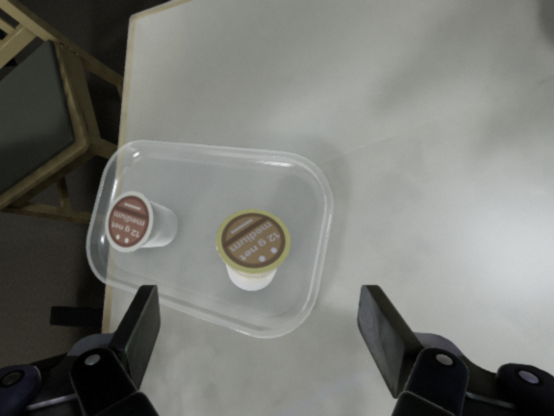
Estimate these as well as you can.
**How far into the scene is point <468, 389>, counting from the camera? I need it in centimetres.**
Around 9.1cm.

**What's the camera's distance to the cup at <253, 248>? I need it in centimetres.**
About 20.5cm.

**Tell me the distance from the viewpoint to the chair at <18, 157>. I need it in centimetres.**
Looks like 80.3cm.

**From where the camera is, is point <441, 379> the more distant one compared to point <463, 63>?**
No

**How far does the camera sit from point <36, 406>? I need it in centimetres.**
Depth: 7.4cm.

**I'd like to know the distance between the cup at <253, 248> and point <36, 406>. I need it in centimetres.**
That's roughly 14.1cm.

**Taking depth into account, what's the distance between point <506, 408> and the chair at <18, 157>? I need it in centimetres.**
Somewhere around 107.8cm.

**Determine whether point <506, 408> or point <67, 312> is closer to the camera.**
Point <506, 408> is closer.

